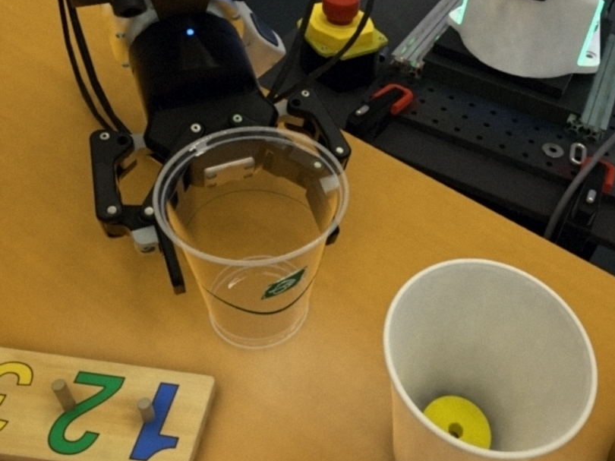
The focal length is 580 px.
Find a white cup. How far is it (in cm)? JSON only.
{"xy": [547, 371], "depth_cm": 27.1}
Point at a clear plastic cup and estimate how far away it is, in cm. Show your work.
Location: (231, 212)
Opposite edges: (217, 132), (308, 307)
Span in pixels = sqrt((308 - 217)**2 + (307 - 132)**2) = 197 px
Actual span ~ 11.4 cm
Distance = focal length * actual span / span in pixels = 580 * 11.4 / 197 = 33.6 cm
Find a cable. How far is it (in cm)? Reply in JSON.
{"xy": [598, 153], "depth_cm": 57.1}
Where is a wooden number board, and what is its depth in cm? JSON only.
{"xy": [149, 443], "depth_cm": 28.6}
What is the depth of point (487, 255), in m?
0.415
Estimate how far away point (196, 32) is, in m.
0.362
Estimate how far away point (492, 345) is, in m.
0.297
